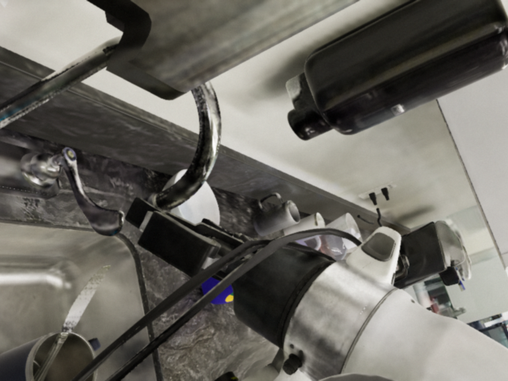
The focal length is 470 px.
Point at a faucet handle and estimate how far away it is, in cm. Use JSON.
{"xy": [101, 222], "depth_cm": 51.6}
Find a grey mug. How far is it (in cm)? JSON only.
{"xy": [264, 219], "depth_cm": 102.3}
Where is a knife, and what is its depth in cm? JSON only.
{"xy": [77, 313], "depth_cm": 56.6}
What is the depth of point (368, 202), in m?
1.575
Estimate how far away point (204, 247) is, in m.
0.324
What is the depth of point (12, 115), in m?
0.421
